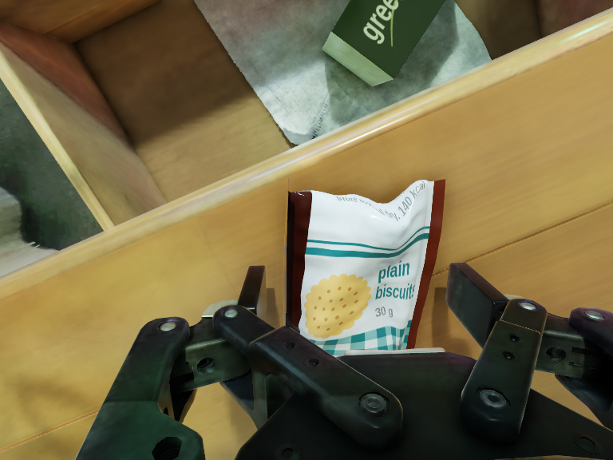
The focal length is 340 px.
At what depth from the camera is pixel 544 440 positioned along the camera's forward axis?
2.73 inches

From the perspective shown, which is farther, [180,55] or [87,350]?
[180,55]

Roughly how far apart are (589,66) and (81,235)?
1.21 meters

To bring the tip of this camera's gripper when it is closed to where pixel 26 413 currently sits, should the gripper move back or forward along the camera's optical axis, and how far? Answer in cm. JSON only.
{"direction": "forward", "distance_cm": 2.3}

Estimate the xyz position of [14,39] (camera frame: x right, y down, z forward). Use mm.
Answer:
(-228, -149, 271)

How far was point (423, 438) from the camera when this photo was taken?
0.07m

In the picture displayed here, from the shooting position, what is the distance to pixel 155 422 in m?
0.07

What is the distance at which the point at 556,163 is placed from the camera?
6.56 inches

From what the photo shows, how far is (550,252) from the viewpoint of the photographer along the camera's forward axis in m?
0.18

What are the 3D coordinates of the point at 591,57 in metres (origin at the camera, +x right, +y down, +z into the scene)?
(0.129, -0.078, 0.153)

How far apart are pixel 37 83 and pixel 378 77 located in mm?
290

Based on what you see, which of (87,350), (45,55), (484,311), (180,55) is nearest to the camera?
(484,311)

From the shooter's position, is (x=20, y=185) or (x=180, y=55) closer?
(x=180, y=55)

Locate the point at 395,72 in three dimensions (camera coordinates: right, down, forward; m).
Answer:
(0.079, -0.139, 0.301)

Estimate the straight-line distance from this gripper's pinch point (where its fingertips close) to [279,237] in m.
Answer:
0.04

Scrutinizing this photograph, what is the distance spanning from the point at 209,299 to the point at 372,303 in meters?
0.08

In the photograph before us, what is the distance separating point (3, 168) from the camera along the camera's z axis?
980mm

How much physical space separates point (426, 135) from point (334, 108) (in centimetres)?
24.3

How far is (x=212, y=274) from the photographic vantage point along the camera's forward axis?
6.91 inches

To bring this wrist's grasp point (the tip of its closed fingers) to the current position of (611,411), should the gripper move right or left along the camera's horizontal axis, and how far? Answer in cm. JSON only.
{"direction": "right", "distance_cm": 6.5}

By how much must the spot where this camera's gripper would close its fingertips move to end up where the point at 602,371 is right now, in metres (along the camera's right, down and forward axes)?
(0.076, 0.027, -0.059)

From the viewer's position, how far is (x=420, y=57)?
37.4 cm

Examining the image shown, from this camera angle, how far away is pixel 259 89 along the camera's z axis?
1.228 feet

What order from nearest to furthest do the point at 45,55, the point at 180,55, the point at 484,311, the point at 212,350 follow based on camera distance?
the point at 212,350
the point at 484,311
the point at 45,55
the point at 180,55

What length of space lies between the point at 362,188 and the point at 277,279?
0.210 feet

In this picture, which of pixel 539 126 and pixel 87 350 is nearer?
pixel 539 126

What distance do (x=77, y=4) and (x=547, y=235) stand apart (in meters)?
0.39
